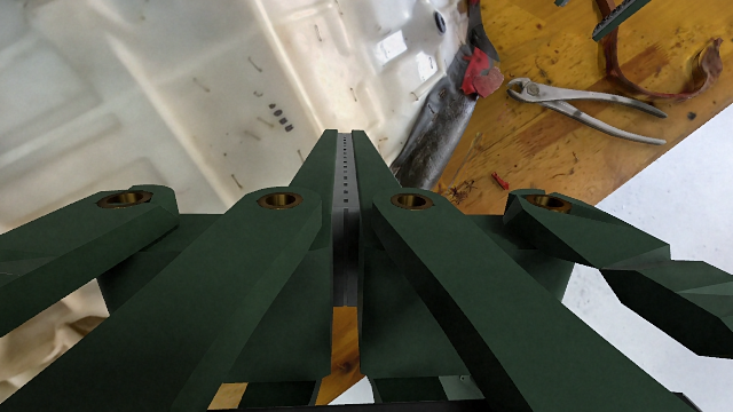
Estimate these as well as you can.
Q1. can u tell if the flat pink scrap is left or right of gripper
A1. Right.

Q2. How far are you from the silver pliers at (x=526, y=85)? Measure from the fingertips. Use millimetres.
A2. 325 millimetres.

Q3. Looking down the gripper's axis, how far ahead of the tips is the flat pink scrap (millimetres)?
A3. 203 millimetres.

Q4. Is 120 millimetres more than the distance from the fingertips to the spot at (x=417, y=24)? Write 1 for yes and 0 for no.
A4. 0

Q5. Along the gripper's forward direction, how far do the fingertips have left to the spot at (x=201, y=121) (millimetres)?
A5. 67 millimetres.

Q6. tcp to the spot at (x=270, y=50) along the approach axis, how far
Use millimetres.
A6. 70 millimetres.

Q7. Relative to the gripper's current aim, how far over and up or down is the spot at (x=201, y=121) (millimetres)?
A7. Left 77 millimetres, then up 5 millimetres.

